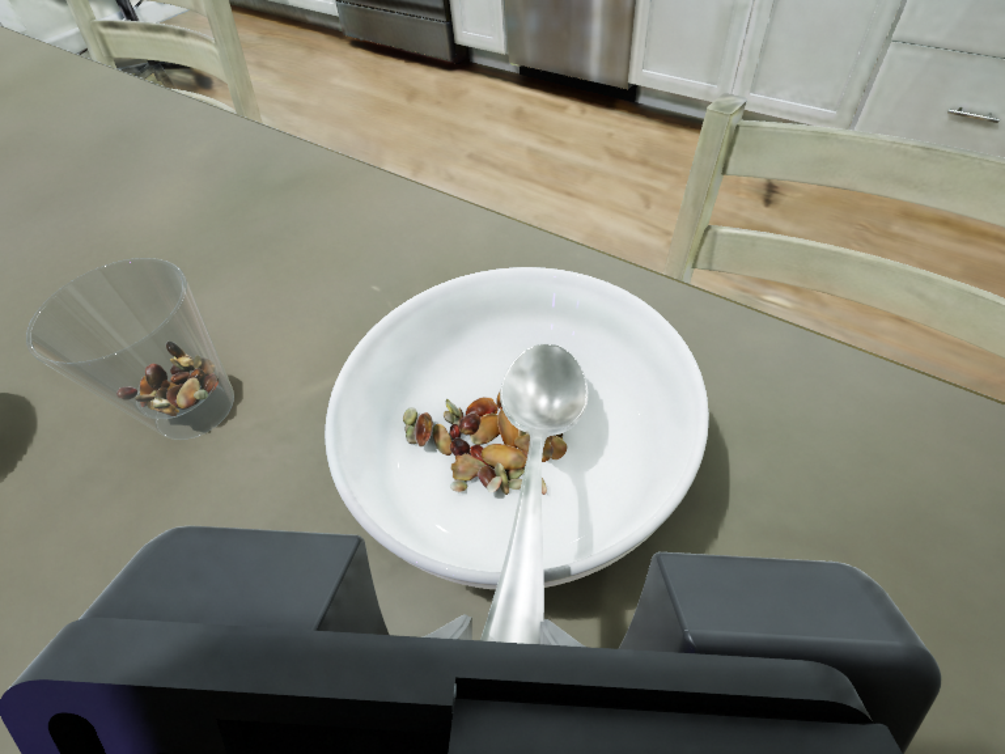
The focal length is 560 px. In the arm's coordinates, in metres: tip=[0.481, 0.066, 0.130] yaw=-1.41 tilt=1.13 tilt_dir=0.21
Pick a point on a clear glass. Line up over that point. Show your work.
Clear glass: pixel (140, 369)
Spot straight below the gripper: (522, 698)
Error right in the image ≈ -0.183 m
Error up in the image ≈ 0.119 m
Image right, in the arm's axes = (cos(yaw), sin(yaw)) = (cos(-1.41), sin(-1.41)) = (0.160, -0.987)
Image up, in the arm's axes = (-sin(yaw), cos(yaw)) = (0.987, 0.160)
Move = error right × image right + error up × image up = -0.183 × (0.160, -0.987) + 0.119 × (0.987, 0.160) = (0.088, 0.200) m
Target = tip + move = (0.481, 0.066) + (0.088, 0.200) = (0.569, 0.266) m
Length of the move = √(0.088² + 0.200²) = 0.219 m
Lined up before the move (within 0.02 m)? 0.219 ≥ 0.02, so no
